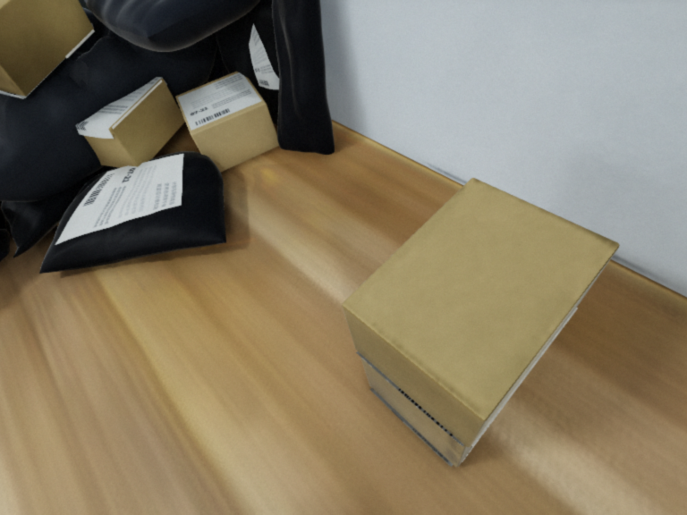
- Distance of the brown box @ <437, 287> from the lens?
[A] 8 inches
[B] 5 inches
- A
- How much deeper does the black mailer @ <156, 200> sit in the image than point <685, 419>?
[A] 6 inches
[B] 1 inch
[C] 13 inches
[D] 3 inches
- A
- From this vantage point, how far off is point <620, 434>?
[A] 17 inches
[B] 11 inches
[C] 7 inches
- B
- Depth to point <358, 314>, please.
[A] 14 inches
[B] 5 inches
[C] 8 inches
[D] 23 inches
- C
